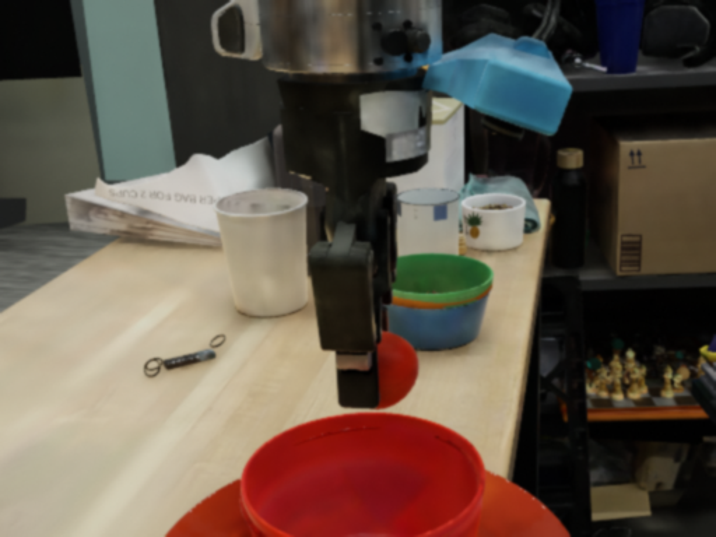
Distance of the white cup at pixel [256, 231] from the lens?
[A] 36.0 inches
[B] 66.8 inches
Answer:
A
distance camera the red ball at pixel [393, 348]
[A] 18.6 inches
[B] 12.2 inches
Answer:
A
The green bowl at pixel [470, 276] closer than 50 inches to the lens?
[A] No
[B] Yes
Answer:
B
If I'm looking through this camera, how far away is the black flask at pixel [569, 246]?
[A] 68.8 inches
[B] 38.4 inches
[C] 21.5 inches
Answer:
A
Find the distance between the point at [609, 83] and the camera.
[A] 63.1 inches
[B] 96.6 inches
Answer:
A
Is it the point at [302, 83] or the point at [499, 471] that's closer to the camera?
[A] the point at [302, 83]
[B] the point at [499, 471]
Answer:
A
